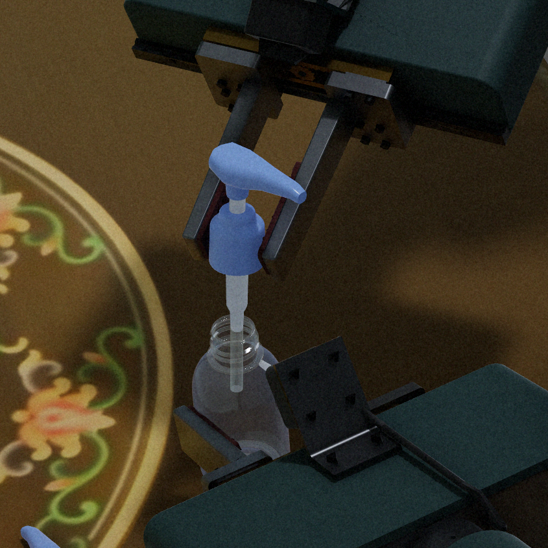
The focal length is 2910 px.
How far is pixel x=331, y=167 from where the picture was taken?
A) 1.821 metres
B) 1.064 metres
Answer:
B
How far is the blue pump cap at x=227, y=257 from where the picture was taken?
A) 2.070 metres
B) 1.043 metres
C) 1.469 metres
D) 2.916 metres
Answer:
B
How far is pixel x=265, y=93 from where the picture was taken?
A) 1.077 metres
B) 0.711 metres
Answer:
A
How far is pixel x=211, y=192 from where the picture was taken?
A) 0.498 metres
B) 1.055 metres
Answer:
B
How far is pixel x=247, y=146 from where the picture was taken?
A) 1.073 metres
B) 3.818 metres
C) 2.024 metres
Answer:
A
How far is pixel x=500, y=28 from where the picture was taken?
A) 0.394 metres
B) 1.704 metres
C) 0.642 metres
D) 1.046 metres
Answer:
D
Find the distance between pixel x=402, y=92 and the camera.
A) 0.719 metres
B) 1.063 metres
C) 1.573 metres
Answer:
B
